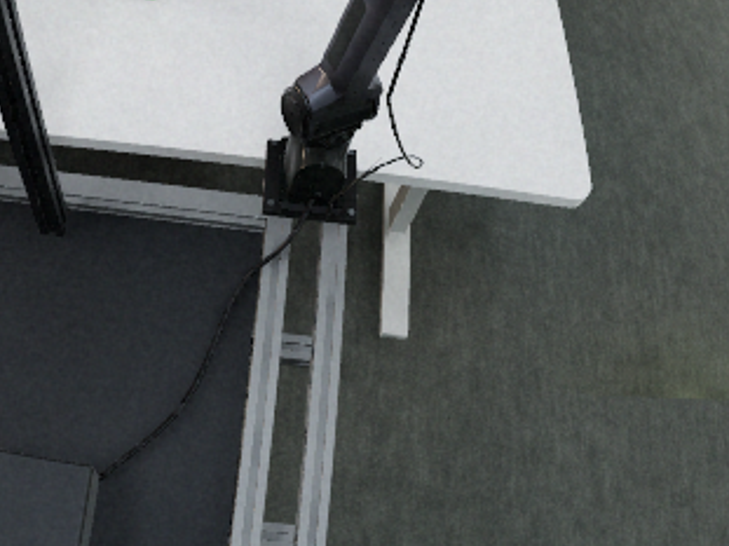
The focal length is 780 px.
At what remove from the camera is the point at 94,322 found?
0.854 m

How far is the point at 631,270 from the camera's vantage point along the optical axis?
2.007 m

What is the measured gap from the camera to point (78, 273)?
874 mm

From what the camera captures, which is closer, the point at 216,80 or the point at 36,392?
the point at 36,392

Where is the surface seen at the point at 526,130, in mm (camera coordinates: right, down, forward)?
(246, -209, 1148)

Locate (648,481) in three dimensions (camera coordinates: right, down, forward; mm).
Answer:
(695, 496, 1771)

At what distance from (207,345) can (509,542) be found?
3.456ft

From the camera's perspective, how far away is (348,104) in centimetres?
80.6

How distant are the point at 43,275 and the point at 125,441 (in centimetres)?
22.5

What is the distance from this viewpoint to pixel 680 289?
6.620ft

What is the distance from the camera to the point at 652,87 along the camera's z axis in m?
2.317

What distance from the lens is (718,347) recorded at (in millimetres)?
1968

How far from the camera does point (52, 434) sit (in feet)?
2.594

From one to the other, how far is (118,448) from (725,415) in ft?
5.375

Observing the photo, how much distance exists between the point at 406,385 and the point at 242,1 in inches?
37.01

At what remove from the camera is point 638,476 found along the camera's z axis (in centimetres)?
177.1

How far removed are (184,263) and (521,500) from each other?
1.098 m

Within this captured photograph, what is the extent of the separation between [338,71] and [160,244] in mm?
318

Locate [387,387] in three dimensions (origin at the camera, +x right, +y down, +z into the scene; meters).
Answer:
(0.055, 0.254, 1.734)
